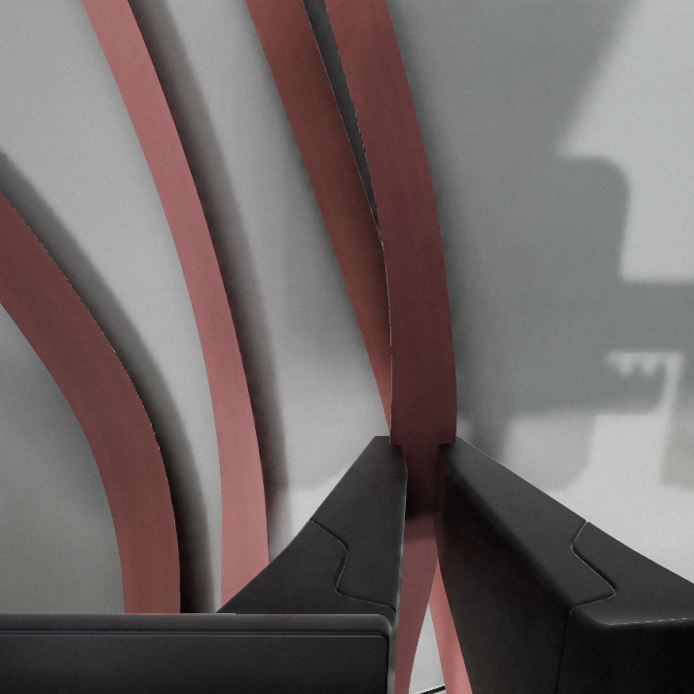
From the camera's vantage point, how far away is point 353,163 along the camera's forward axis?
0.102m

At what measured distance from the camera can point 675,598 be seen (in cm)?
6.0

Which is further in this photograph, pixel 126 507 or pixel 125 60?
pixel 126 507

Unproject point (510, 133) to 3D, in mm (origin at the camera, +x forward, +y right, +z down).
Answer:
(106, 26, -34)

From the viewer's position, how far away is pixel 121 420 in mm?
116

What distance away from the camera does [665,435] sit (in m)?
0.125

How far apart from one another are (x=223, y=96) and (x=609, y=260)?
0.227 ft

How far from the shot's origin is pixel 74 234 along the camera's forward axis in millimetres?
110

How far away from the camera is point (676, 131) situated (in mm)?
106

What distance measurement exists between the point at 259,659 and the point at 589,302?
96mm

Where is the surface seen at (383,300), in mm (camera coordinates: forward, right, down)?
(111, 6, -8)

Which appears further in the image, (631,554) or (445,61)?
(445,61)

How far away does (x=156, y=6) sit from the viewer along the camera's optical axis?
0.098 meters

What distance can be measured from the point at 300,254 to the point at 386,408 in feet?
0.104

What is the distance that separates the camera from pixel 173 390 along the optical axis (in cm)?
12.0

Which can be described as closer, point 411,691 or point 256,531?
point 256,531

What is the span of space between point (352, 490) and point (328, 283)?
4.1 cm
